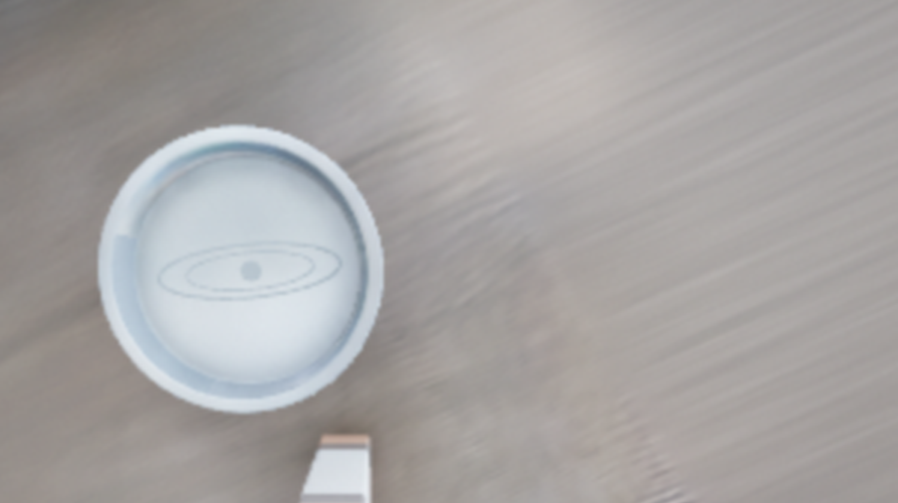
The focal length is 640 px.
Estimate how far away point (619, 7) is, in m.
0.20
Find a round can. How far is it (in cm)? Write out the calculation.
Pixel: (286, 251)
Endpoints: (139, 168), (341, 370)
Apparent size = sqrt((341 - 139)^2 + (370 - 168)^2) = 286 px
Actual size ≈ 6.3 cm
Distance = focal length * actual size / apparent size = 640 * 6.3 / 286 = 14.1 cm
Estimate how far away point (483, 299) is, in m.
0.20
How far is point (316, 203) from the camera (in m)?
0.15
